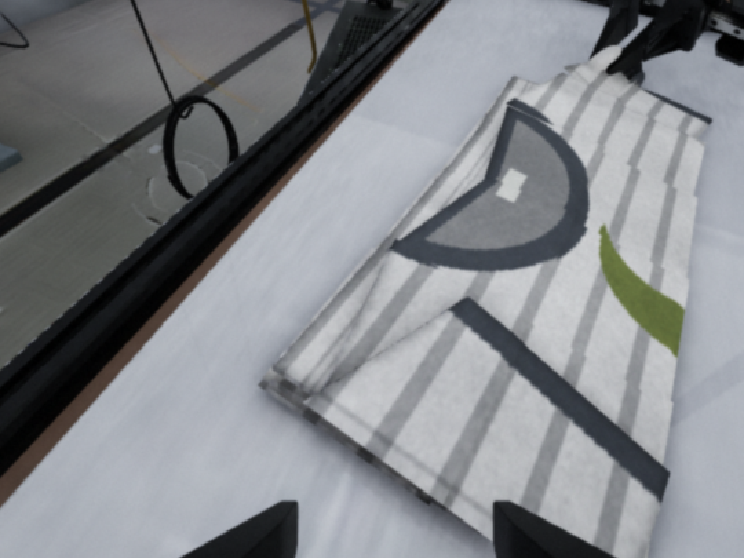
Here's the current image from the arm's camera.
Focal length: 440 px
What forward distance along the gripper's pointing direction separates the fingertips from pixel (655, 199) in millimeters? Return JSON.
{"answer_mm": 183}
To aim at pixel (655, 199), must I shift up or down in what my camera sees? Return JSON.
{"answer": "up"}
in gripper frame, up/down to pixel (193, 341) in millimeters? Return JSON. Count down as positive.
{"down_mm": -28}
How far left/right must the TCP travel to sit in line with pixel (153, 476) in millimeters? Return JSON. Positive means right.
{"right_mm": -86}
